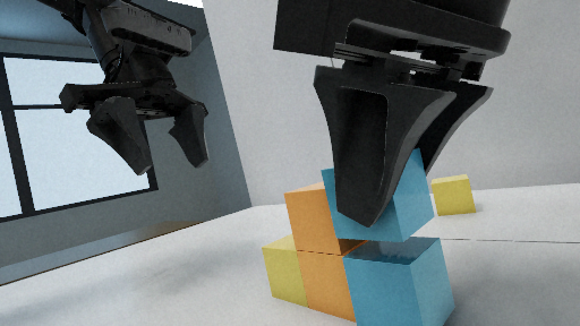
- Camera distance of the spot at pixel x=526, y=34?
- 0.366 meters.
- In the actual world, the yellow block at x=284, y=247 is how far from the orange block at x=321, y=266?
- 0.038 meters.
- In terms of distance from the camera, does the yellow block at x=284, y=247 exceed the orange block at x=321, y=266?
- Yes.
- Estimate the camera's range to the spot at pixel x=483, y=145.
- 0.423 meters.
- Using depth, how far is the spot at pixel x=419, y=273 from the spot at pixel x=483, y=145?
- 0.367 meters.
